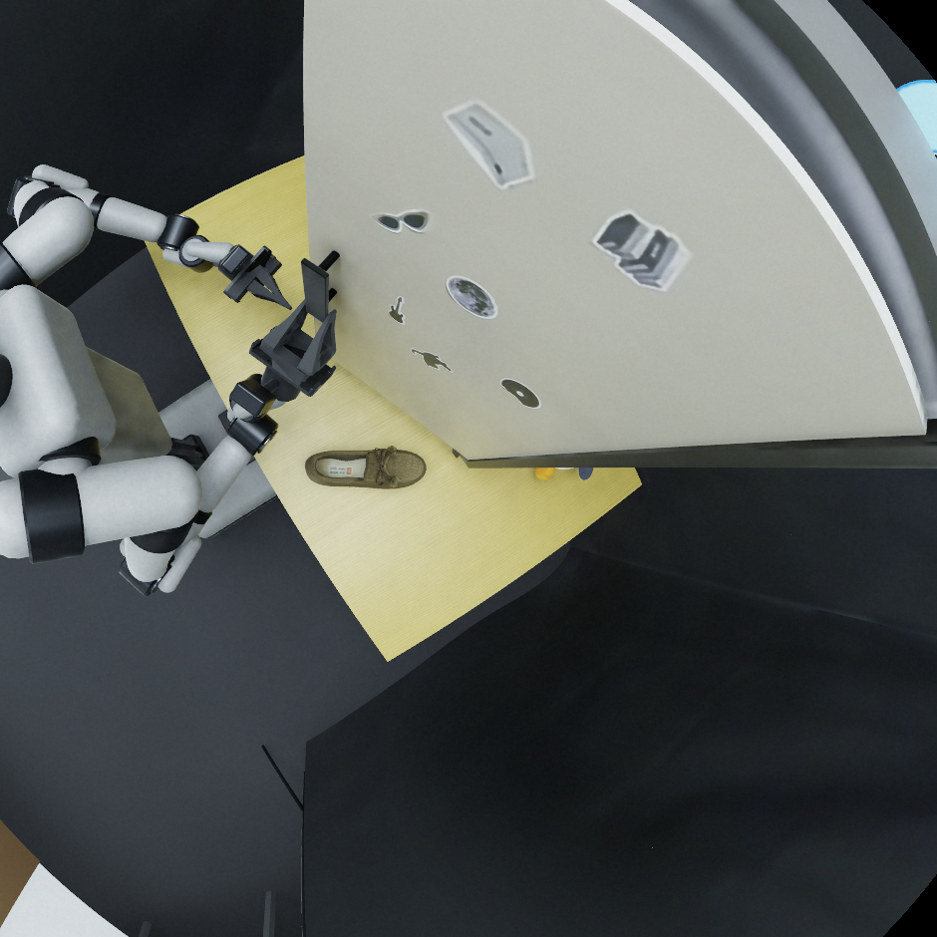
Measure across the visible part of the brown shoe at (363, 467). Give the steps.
True size ≈ 25.2 cm
Endpoints: (305, 467), (426, 467)
Size in the image = 426 − 305 = 121 px
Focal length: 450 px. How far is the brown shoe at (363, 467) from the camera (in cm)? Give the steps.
Depth = focal length × true size ÷ size in the image = 450 × 25.2 ÷ 121 = 93.7 cm
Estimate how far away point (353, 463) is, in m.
0.943
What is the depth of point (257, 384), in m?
0.499
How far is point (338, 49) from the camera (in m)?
0.154
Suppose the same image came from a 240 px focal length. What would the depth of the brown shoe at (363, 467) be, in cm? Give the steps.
Depth = focal length × true size ÷ size in the image = 240 × 25.2 ÷ 121 = 50.0 cm
